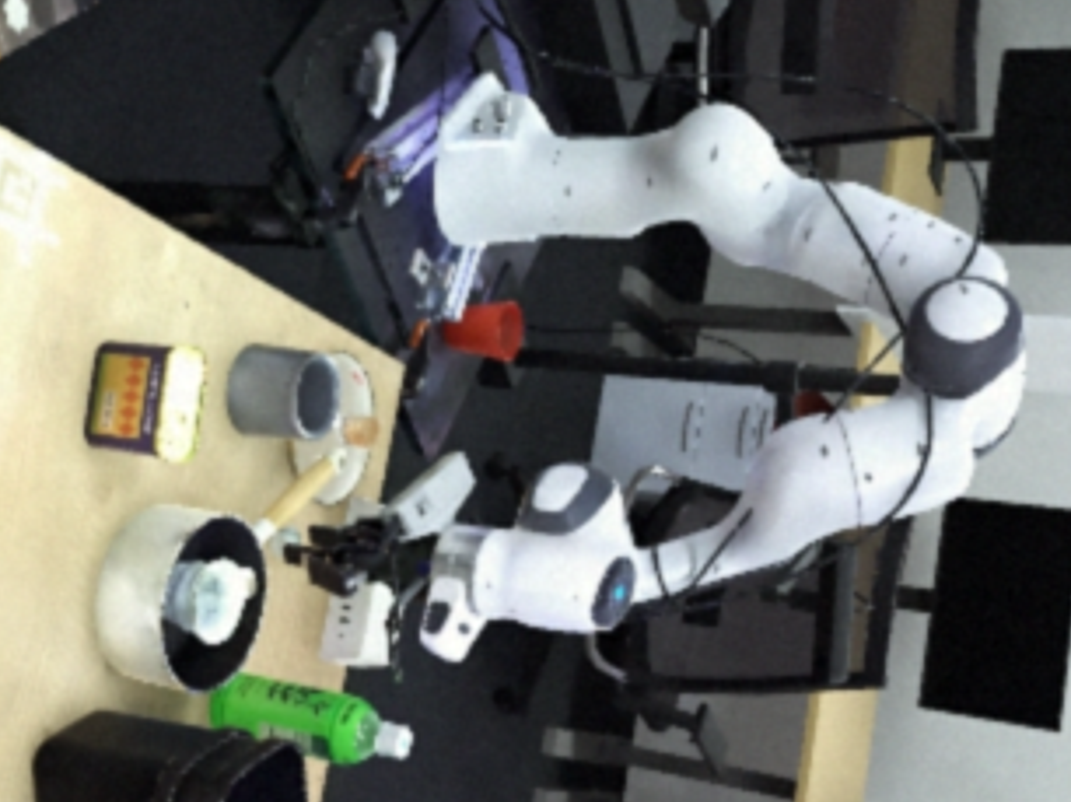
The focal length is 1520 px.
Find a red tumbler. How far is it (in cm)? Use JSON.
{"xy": [491, 341], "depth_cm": 189.8}
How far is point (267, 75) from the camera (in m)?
1.561
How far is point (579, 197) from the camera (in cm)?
168.6
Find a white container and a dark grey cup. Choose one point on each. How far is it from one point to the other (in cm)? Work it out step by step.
White container: pixel (215, 611), depth ≈ 139.5 cm
Dark grey cup: pixel (274, 386), depth ≈ 146.5 cm
Offset across the image ≈ 21.3 cm
Depth offset = 146.5 − 139.5 = 7.0 cm
Distance = √(offset across the image² + depth offset²) = √(21.3² + 7.0²) = 22.4 cm
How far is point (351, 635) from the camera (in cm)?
166.9
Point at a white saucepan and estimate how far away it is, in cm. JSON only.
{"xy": [173, 541], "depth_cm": 132.5}
